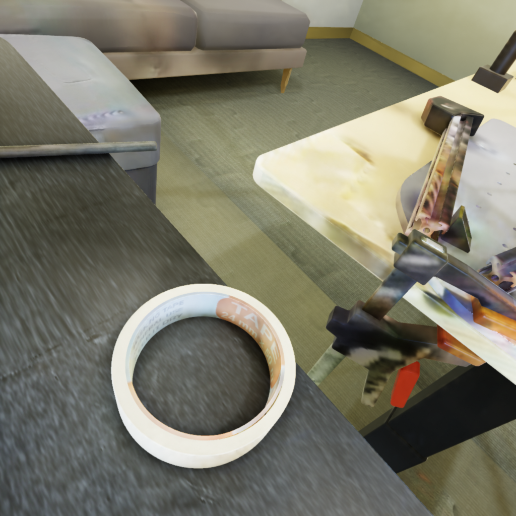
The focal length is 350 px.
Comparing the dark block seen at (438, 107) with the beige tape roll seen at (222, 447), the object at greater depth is the dark block.
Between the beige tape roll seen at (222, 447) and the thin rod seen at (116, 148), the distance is 0.263 meters.
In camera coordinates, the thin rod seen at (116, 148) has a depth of 0.307 meters.
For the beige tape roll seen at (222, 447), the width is 0.090 meters.
